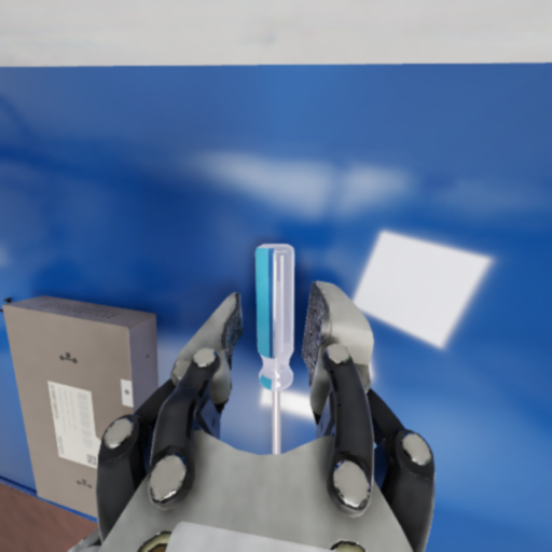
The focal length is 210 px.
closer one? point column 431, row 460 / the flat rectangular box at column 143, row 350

point column 431, row 460

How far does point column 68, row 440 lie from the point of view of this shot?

162 mm

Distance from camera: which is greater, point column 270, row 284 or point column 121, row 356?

point column 121, row 356

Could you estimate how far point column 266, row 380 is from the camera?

126 mm

